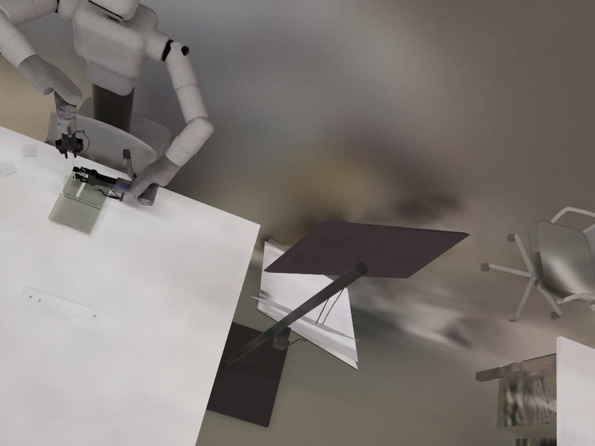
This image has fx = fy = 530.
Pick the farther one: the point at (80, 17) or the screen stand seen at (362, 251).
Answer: point at (80, 17)
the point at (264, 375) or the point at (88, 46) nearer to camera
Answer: point at (88, 46)
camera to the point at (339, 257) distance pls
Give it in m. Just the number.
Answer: 1.56
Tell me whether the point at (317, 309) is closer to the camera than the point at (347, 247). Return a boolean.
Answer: false
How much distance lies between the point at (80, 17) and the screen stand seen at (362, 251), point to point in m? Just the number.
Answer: 1.25
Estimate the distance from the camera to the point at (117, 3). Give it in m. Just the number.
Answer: 1.65
